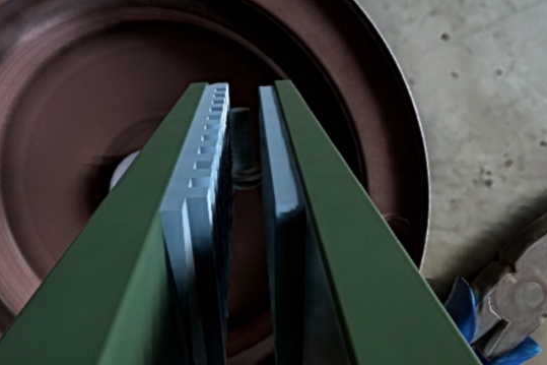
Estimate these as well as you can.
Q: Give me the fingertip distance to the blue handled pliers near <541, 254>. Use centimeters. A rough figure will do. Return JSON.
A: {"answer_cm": 14}
